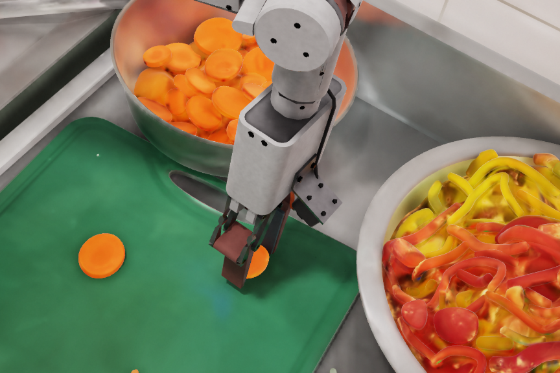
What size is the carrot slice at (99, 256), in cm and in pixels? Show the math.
Real size ~ 4.3 cm
Endpoints: (84, 272), (118, 238)
Size in pixels = sqrt((118 - 84)**2 + (272 - 238)**2) = 48 px
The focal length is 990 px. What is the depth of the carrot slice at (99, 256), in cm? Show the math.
Distance from the camera = focal length * real size / size in pixels = 990 * 4.3 / 48 = 88.7 cm
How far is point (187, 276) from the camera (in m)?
0.847
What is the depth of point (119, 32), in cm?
91.0
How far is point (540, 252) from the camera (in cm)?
78.8
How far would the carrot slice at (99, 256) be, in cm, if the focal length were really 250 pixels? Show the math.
Distance from the camera = focal length * real size / size in pixels = 250 * 4.3 / 48 = 22.4 cm
